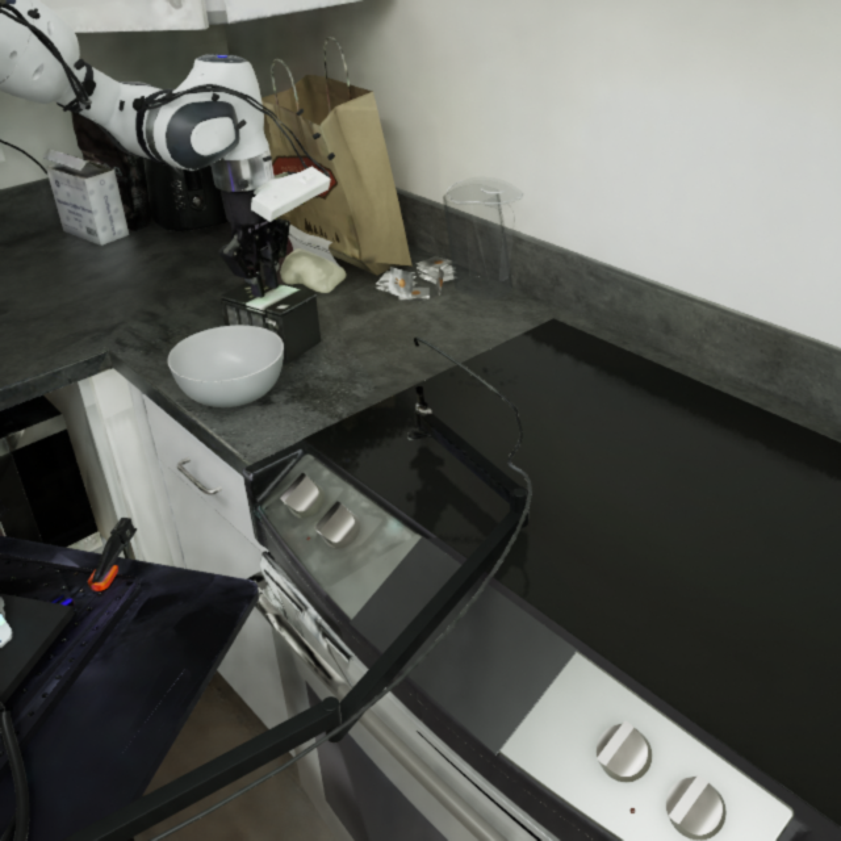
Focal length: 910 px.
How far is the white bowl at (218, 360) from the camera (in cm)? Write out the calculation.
Real size ≈ 16.9 cm
Edges: (168, 366), (282, 366)
Size in pixels = 282 - 168 = 114 px
Depth = focal length · real size / size in pixels = 910 · 16.9 / 114 = 134.9 cm
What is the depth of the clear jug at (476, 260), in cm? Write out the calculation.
Real size ≈ 16.8 cm
Edges: (475, 298), (479, 205)
Size in pixels = √((479 - 475)² + (298 - 205)²) = 93 px
Depth = focal length · real size / size in pixels = 910 · 16.8 / 93 = 164.4 cm
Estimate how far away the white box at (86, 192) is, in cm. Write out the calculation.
Real size ≈ 18.1 cm
Edges: (76, 156), (101, 245)
Size in pixels = √((101 - 76)² + (245 - 156)²) = 92 px
Depth = focal length · real size / size in pixels = 910 · 18.1 / 92 = 179.0 cm
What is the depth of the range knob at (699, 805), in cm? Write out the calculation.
Real size ≈ 4.8 cm
Edges: (676, 829), (716, 789)
Size in pixels = √((716 - 676)² + (829 - 789)²) = 57 px
Depth = focal length · real size / size in pixels = 910 · 4.8 / 57 = 76.6 cm
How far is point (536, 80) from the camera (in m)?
1.442
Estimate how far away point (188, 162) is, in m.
1.208
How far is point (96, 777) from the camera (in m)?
0.918
